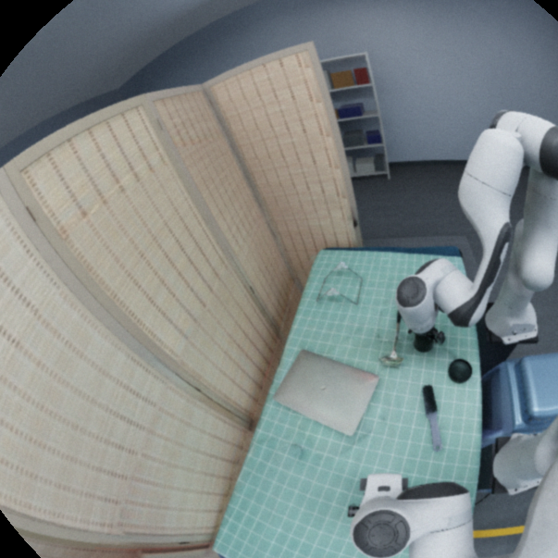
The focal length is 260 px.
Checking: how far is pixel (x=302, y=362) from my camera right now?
Maybe 86.3 cm.
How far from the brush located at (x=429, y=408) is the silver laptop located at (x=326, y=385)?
Estimated: 33.8 cm.
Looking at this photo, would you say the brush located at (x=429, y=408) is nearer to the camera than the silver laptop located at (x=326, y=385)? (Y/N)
Y
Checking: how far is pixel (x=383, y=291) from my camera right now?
It's 97.4 cm away.
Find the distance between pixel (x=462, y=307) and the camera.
Close to 42.9 cm.
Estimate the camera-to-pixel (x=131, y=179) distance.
About 52.8 cm.
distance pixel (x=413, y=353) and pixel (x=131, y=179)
roughly 96.8 cm
